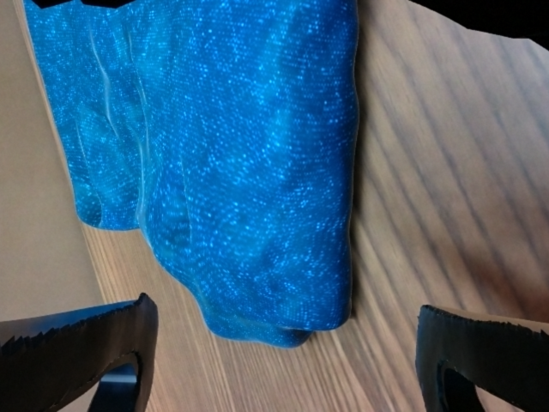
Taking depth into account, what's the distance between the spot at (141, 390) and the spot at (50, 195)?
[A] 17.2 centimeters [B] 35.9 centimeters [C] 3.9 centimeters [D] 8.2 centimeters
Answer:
[B] 35.9 centimeters
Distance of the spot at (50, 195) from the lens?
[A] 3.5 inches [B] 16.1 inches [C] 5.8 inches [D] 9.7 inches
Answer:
[B] 16.1 inches
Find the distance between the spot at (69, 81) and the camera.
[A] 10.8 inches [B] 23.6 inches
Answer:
[A] 10.8 inches
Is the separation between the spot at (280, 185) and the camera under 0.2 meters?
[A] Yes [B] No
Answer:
[A] Yes
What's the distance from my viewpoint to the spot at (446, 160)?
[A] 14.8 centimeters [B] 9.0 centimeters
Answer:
[A] 14.8 centimeters
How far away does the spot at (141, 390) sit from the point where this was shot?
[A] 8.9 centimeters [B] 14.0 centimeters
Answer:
[A] 8.9 centimeters
